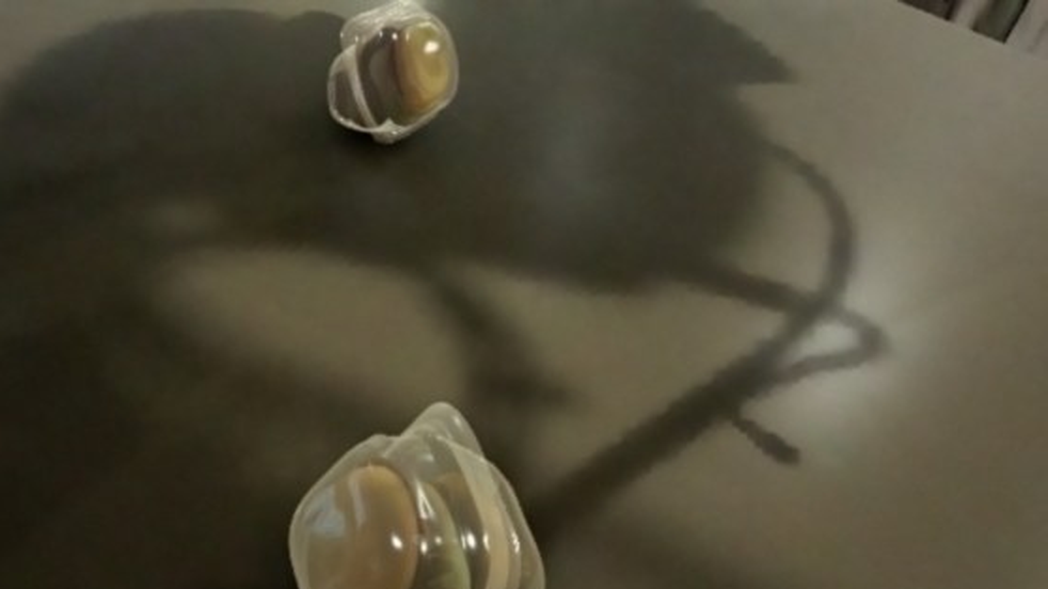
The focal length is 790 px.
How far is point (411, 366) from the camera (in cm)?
17.4
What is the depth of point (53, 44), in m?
0.271
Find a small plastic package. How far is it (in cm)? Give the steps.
Location: (403, 51)
Edge pixels: (329, 101), (453, 39)
Apparent size = √((453 - 329)² + (101 - 39)²) = 139 px
True size ≈ 4.2 cm
Depth = focal length · true size / apparent size = 790 · 4.2 / 139 = 23.9 cm
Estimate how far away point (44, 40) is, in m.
0.272
